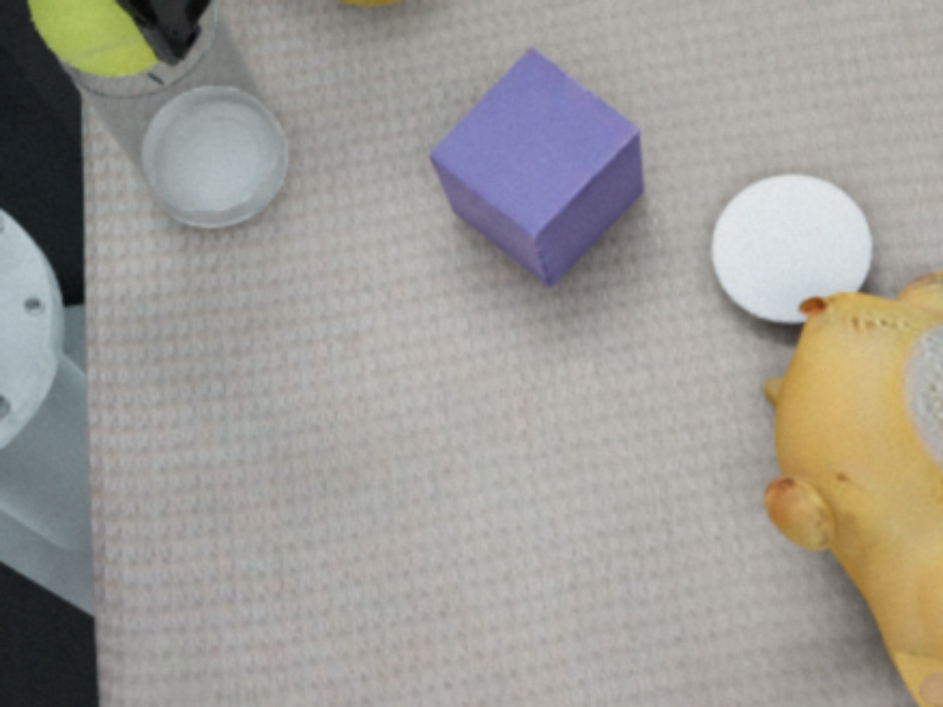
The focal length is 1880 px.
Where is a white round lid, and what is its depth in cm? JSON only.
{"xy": [819, 239], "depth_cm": 90.9}
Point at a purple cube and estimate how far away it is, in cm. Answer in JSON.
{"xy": [544, 203], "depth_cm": 86.5}
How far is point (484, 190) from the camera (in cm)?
86.9
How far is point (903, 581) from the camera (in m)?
0.795
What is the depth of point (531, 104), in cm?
88.3
